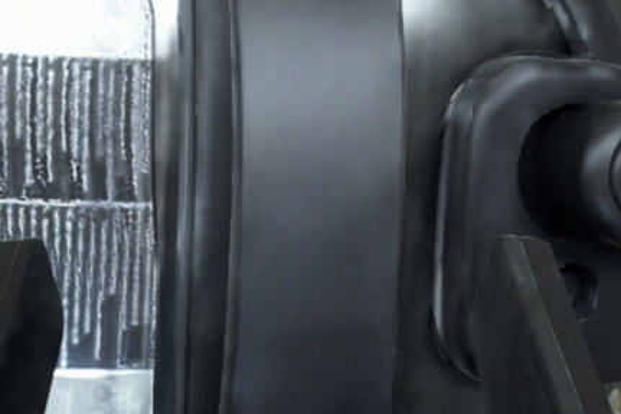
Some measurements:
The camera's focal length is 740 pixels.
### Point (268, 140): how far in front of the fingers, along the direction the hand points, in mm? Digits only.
9

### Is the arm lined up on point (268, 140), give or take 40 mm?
Yes.

